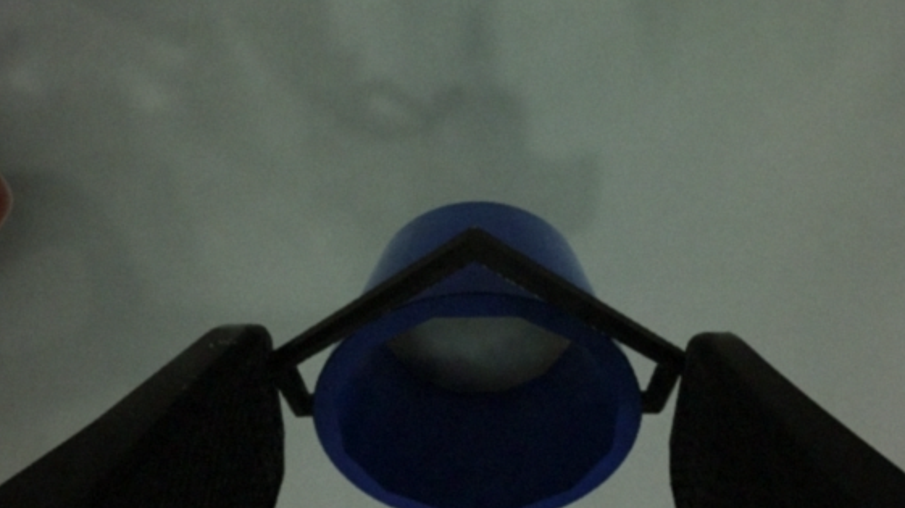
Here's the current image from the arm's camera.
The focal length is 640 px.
1. I'd like the distance from the camera to the blue container at (489, 424). Give it in meters. Tell me briefly.
The distance between the lens and the blue container at (489, 424) is 0.107 m.
2. Estimate the blue container at (489, 424)'s real width, not how big it looks in the image. Give it in meters. Tell me briefly.
A gripper closing on the blue container at (489, 424) needs an opening of about 0.045 m.
